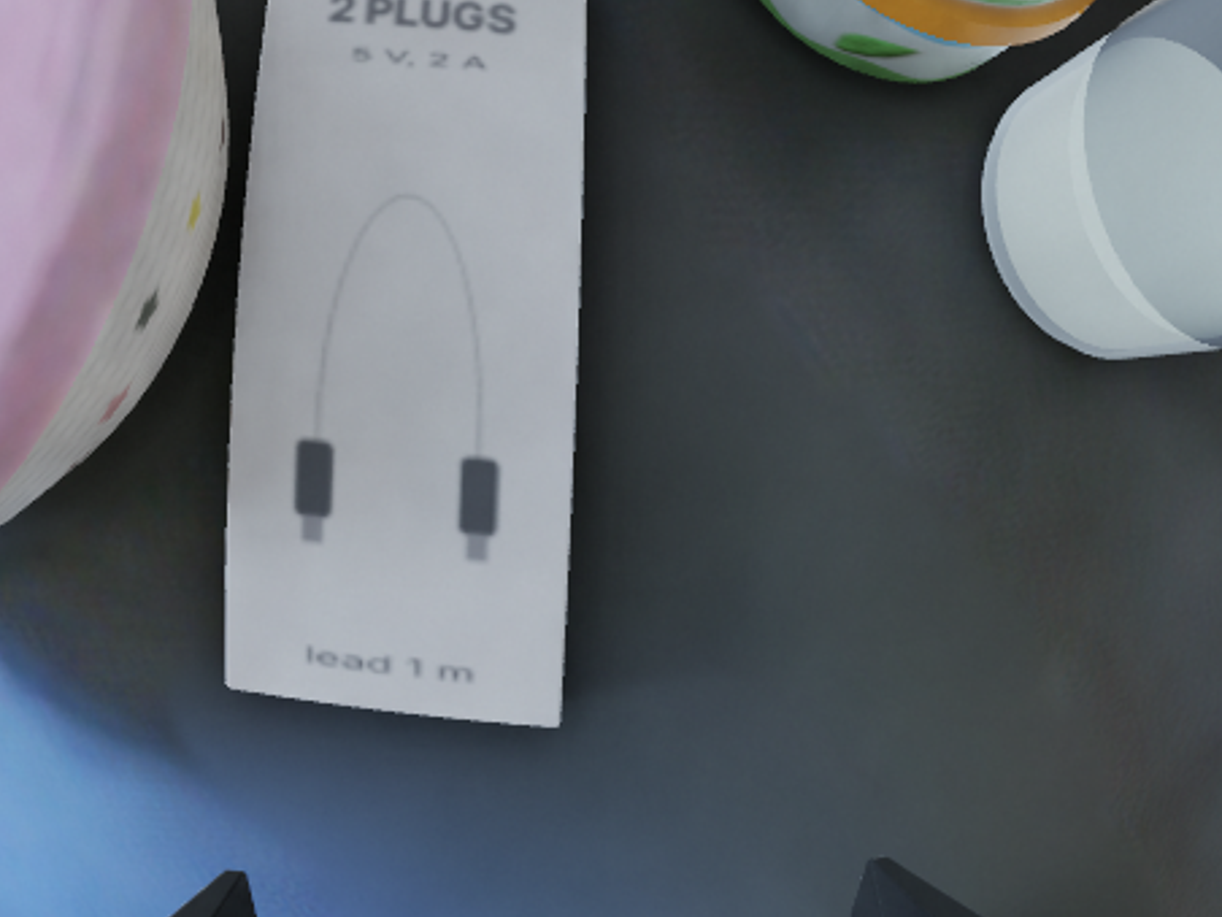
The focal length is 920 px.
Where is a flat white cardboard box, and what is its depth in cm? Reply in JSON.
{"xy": [355, 577], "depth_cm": 19.2}
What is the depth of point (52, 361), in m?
0.125
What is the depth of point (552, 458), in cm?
19.4
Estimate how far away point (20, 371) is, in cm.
12.0
